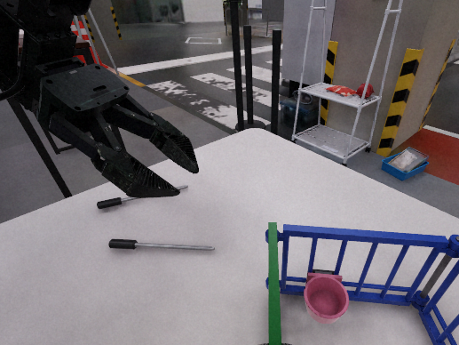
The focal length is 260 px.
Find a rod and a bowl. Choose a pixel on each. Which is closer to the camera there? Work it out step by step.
Rod: pixel (122, 243), depth ≈ 35.0 cm
Bowl: pixel (327, 302), depth ≈ 26.3 cm
Comparison: 26.3 < 35.0
Closer to the camera: bowl
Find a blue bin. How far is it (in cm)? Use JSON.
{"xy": [394, 171], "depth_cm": 186.2}
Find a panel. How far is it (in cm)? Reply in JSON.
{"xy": [273, 273], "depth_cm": 19.8}
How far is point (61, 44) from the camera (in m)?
0.259
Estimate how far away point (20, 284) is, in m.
0.314
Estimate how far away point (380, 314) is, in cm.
28.5
